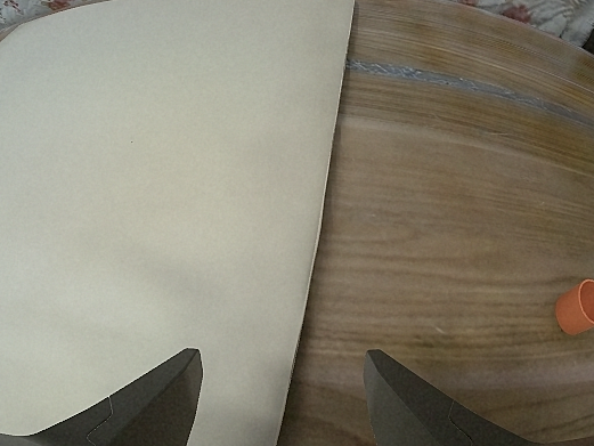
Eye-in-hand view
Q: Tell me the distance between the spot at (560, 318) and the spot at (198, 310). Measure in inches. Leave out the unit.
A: 8.3
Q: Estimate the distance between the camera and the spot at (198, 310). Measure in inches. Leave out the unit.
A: 6.1
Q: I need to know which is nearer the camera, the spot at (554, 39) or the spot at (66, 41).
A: spot at (66, 41)
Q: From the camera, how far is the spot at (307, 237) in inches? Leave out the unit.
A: 7.0
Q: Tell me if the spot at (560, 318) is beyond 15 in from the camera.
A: no
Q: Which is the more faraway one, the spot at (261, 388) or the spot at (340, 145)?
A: spot at (340, 145)
